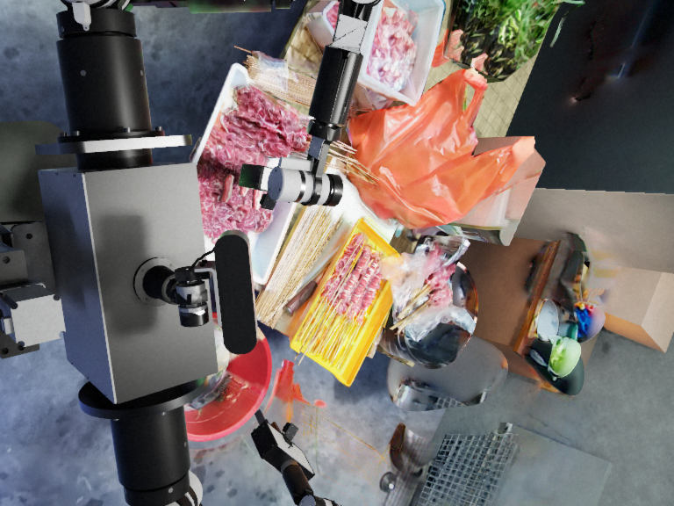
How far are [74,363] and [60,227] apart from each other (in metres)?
0.239

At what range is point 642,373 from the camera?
2.470 metres

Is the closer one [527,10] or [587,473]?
[527,10]

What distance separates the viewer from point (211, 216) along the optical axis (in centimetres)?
132.4

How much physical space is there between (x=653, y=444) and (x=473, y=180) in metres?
1.493

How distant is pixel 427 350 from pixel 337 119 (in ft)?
2.659

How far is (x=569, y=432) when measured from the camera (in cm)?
255.2

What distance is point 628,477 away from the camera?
2318 mm

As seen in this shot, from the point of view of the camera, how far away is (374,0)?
0.945m

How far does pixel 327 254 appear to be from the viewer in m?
1.516

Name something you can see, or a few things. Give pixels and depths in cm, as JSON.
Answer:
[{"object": "meat skewers", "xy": [353, 312], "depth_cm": 152.1}, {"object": "clear plastic bag", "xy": [427, 257], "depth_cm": 156.6}, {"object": "red plastic bag", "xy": [411, 169], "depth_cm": 145.0}]

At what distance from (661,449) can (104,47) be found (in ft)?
7.541

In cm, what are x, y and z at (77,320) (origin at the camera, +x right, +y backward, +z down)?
(-40.5, -98.0, 10.5)

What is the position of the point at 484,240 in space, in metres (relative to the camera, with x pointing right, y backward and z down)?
(0.395, -1.675, -0.034)

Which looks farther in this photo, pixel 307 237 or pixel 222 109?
pixel 307 237

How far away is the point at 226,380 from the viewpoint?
206.4 cm

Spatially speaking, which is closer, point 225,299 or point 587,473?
point 225,299

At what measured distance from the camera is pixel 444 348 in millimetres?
1648
